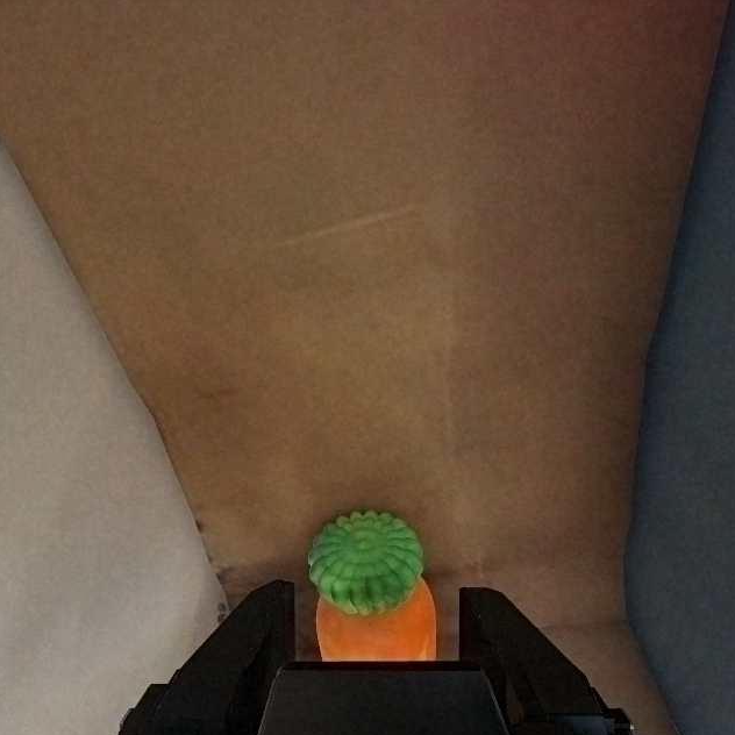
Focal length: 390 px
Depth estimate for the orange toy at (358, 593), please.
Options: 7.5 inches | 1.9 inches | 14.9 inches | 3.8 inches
3.8 inches
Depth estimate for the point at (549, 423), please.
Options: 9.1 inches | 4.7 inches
4.7 inches
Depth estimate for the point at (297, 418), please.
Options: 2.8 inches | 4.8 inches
4.8 inches
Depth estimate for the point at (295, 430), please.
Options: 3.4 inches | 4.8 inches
4.8 inches
